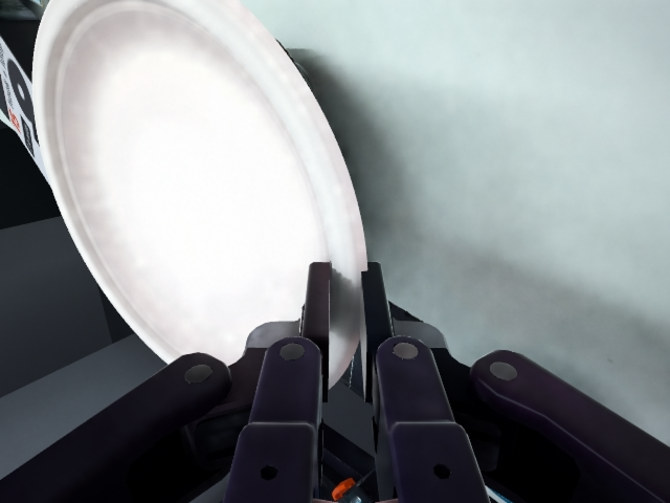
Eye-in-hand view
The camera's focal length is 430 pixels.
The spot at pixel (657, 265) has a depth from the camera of 16.8 centimeters.
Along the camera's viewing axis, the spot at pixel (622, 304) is 18.2 centimeters out.
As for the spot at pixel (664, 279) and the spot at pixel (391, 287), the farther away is the spot at pixel (391, 287).
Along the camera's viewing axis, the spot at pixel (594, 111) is 16.4 centimeters out.
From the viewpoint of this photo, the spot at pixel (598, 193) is 17.3 centimeters away.
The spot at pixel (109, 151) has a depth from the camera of 18.9 centimeters.
